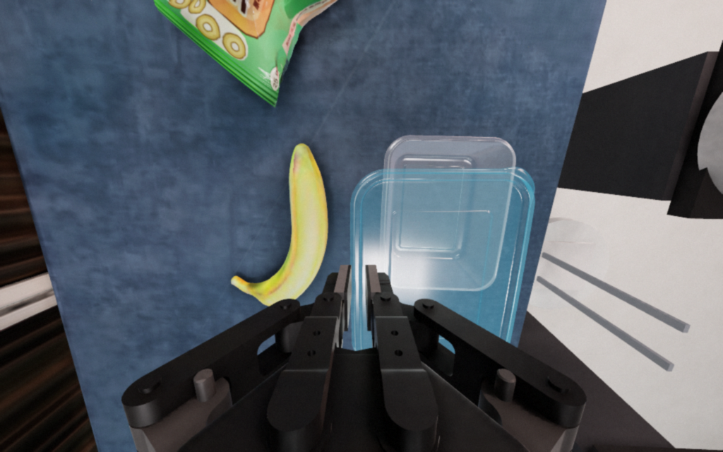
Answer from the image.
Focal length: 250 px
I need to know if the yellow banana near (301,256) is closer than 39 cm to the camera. yes
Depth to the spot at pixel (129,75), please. ~24.9 cm
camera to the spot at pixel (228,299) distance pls ~30.8 cm
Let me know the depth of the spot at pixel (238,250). ~29.1 cm
